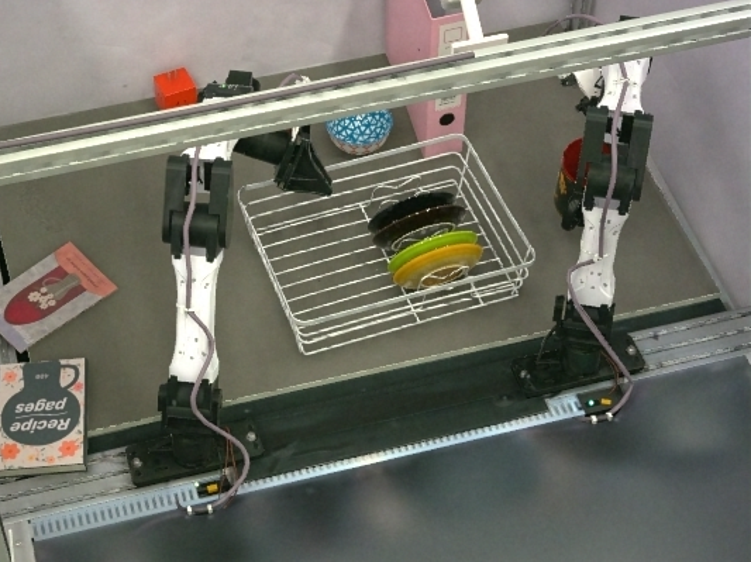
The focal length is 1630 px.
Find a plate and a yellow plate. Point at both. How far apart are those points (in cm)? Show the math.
Plate: pixel (451, 220), depth ≈ 259.7 cm
Yellow plate: pixel (412, 278), depth ≈ 255.7 cm
Offset across the image ≈ 11.3 cm
Depth offset = 259.7 − 255.7 = 4.0 cm
Total distance = √(offset across the image² + depth offset²) = √(11.3² + 4.0²) = 12.0 cm
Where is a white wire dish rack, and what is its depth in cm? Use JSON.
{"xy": [372, 306], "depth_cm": 247.9}
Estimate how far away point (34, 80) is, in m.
2.86
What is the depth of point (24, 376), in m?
2.51
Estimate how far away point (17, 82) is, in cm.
285.2
